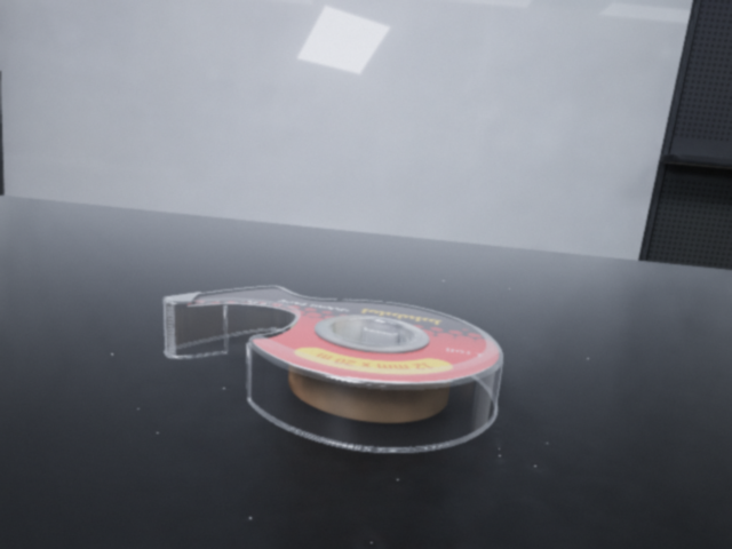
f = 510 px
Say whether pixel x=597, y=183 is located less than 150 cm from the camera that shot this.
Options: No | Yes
Yes
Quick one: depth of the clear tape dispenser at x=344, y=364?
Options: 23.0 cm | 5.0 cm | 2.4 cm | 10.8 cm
10.8 cm
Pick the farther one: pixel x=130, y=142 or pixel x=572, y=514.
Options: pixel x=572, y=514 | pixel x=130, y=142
pixel x=130, y=142
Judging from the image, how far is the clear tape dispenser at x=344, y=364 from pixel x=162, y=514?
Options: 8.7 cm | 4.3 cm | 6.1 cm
4.3 cm
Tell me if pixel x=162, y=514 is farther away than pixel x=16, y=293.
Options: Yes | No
No
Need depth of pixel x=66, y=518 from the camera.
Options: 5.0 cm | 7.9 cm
7.9 cm
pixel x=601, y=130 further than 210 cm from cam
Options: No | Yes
No
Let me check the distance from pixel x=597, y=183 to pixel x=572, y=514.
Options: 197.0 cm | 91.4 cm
91.4 cm
